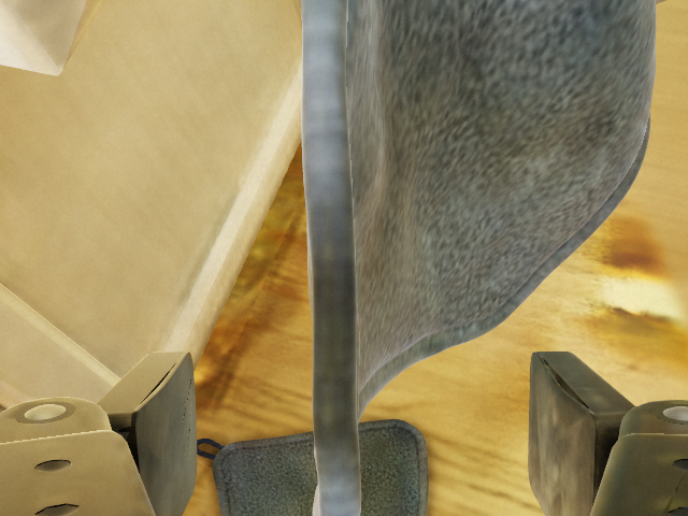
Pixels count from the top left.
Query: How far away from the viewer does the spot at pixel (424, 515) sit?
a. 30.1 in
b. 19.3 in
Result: a
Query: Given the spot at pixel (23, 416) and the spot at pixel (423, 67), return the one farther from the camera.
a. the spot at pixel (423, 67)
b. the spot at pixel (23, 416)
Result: a
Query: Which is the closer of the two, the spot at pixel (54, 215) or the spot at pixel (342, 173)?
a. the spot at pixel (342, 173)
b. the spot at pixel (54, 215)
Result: a
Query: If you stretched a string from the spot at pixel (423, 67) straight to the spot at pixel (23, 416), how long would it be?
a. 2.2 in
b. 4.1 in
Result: b
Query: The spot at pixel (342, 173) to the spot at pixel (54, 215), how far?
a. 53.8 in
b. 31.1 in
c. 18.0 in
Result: c
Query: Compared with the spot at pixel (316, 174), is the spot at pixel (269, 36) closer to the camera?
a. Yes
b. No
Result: b
